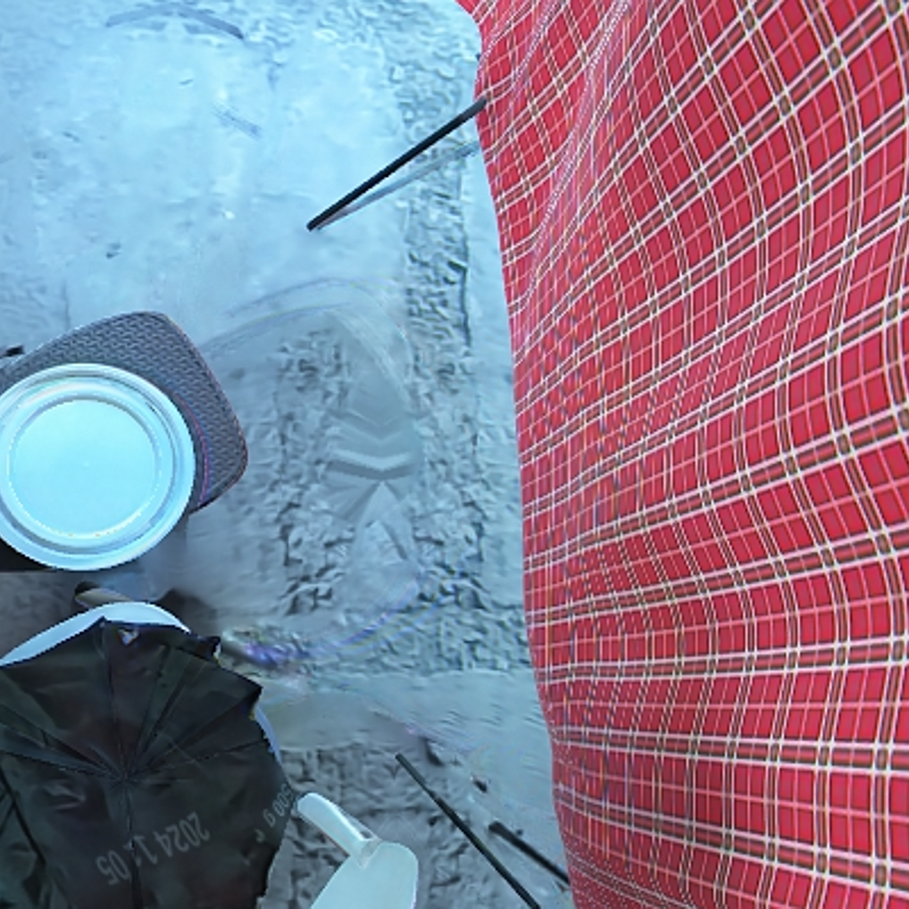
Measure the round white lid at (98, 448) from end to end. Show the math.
Actual size ≈ 25.1 cm
Opposite edges: (6, 541), (158, 389)
Apparent size = sqrt((158 - 6)^2 + (541 - 389)^2) = 215 px
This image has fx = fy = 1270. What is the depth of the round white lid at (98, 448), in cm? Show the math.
Depth = focal length * actual size / apparent size = 1270 * 25.1 / 215 = 148.3 cm
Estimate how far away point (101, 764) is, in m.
1.445
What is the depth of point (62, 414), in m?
1.527
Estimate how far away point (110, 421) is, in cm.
154.1
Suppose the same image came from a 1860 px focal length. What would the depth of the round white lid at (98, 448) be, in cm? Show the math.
Depth = focal length * actual size / apparent size = 1860 * 25.1 / 215 = 217.1 cm
